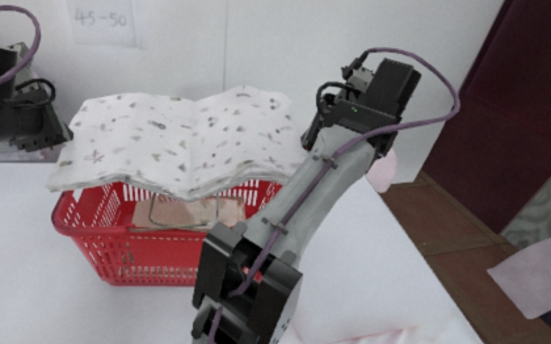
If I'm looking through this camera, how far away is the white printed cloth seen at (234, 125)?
approx. 641 mm
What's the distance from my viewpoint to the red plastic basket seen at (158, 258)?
approx. 618 mm
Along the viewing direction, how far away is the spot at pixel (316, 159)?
approx. 349 mm
